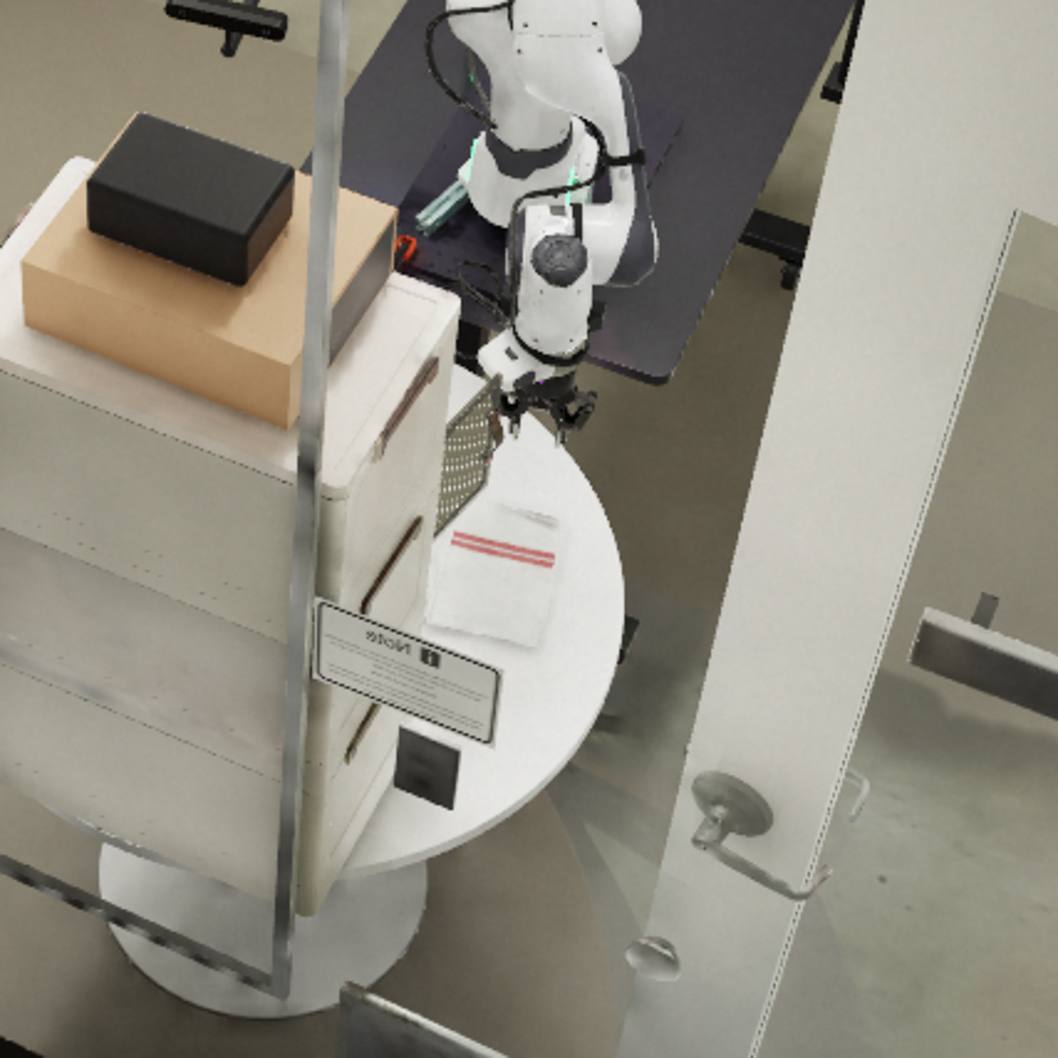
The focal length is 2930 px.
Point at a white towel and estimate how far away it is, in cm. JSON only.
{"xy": [486, 581], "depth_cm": 386.3}
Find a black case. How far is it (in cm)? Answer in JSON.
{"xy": [184, 179], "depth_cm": 294.7}
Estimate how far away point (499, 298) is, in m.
3.676
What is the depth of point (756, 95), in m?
4.375
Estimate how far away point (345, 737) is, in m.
3.337
